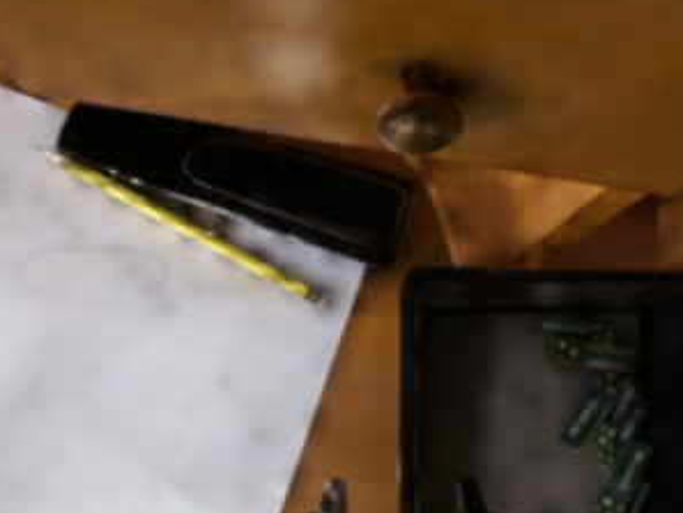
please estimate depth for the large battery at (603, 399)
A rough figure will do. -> approximately 27 cm
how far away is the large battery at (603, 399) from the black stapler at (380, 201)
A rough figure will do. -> approximately 17 cm
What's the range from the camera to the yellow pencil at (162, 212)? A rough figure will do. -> approximately 31 cm
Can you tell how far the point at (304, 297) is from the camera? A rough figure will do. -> approximately 31 cm
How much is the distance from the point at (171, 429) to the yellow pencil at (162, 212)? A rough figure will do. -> approximately 12 cm
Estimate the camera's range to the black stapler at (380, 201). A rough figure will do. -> approximately 30 cm
